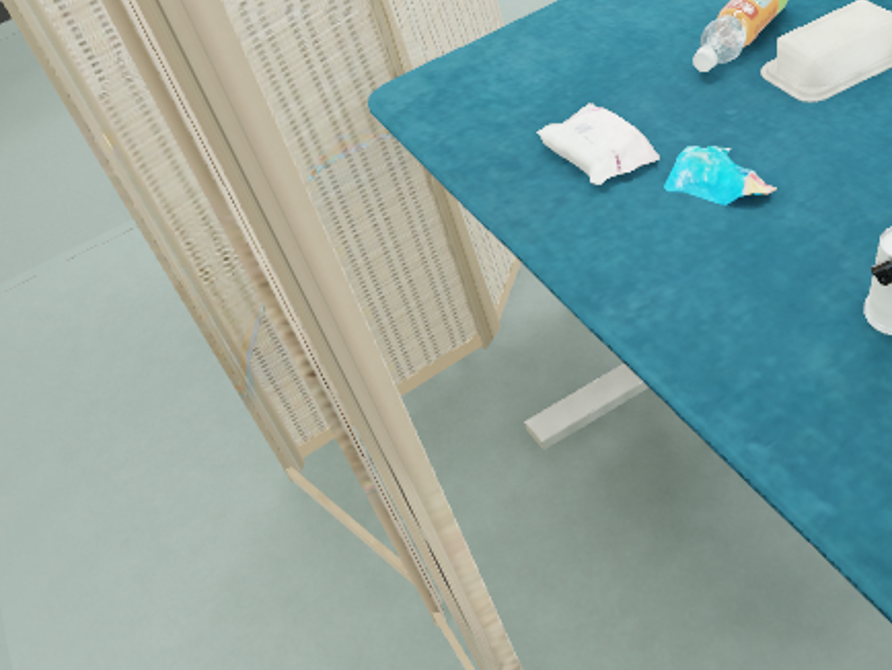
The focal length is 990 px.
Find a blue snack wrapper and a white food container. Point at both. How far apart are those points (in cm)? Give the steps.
Blue snack wrapper: pixel (699, 163), depth ≈ 123.2 cm
White food container: pixel (841, 35), depth ≈ 129.7 cm
Difference across the image ≈ 26.8 cm
Depth difference = 129.7 - 123.2 = 6.5 cm
Straight-line distance = √(difference across the image² + depth difference²) = √(26.8² + 6.5²) = 27.6 cm
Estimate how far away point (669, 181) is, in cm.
123.8
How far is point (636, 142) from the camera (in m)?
1.280
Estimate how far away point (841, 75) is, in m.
1.300
